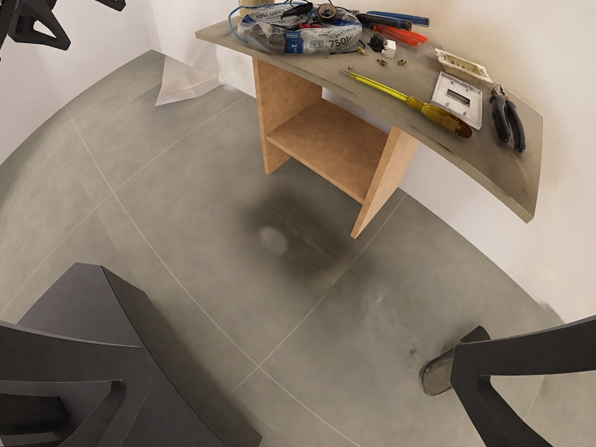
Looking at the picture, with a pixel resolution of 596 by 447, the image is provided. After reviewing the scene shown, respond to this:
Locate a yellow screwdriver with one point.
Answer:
(463, 130)

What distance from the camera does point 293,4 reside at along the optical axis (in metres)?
0.48

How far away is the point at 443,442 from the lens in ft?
1.60

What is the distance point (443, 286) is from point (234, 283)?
600 millimetres

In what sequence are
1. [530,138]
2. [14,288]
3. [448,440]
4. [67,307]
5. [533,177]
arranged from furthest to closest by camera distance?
1. [14,288]
2. [448,440]
3. [67,307]
4. [530,138]
5. [533,177]

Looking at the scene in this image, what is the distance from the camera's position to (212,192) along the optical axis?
85.3cm

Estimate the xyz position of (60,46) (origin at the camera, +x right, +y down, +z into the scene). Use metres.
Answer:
(-0.243, -0.182, 0.158)

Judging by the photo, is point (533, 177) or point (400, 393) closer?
point (533, 177)

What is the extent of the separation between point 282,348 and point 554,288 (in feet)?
2.87

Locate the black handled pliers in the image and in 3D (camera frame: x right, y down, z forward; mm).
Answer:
(496, 103), at (328, -195, 332)

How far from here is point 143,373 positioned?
0.07m

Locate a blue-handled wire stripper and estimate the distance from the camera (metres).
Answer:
(423, 21), 0.414 metres

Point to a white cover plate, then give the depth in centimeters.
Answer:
(475, 108), 34.5 centimeters

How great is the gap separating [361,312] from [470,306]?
34.9cm

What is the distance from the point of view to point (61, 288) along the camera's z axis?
0.43 m

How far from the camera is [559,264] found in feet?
1.76

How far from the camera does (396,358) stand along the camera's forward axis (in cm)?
61.4

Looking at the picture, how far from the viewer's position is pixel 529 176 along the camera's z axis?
0.28 m

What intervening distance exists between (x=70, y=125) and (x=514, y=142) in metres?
1.84

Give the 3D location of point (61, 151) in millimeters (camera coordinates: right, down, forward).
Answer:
(-1211, -365, 980)
